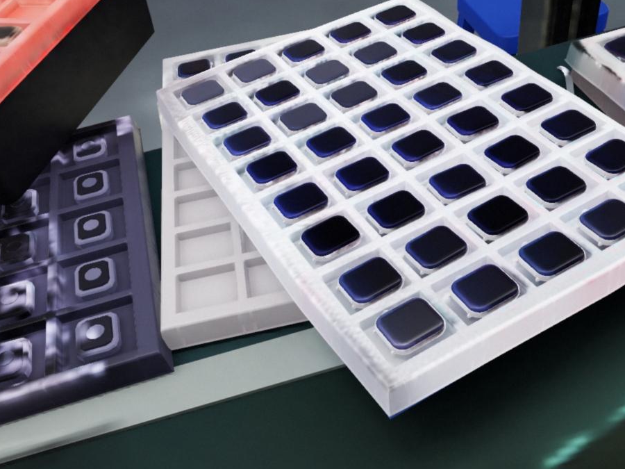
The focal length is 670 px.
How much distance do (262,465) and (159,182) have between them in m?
0.37

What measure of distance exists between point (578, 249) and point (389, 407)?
0.19 meters

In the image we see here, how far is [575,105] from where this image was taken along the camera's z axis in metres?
0.63

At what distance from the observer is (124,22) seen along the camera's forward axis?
0.89 meters

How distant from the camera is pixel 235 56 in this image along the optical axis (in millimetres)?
885

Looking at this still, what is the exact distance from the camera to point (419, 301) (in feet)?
1.59

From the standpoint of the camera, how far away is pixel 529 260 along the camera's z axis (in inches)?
19.68

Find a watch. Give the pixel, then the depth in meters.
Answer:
(346, 234), 0.545 meters

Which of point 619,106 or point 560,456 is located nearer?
point 560,456

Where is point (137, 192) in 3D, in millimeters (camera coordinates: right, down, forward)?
(-182, -44, 709)

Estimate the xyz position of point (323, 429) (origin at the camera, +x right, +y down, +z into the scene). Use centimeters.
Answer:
(0.8, 15.0, 51.1)

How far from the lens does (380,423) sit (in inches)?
20.00

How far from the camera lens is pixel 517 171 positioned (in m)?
0.57

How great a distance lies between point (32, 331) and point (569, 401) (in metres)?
0.46

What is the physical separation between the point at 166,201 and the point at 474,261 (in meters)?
0.33

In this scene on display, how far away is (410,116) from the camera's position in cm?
65.0

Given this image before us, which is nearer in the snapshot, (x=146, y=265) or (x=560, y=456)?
(x=560, y=456)

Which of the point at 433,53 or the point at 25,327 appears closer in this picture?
the point at 25,327
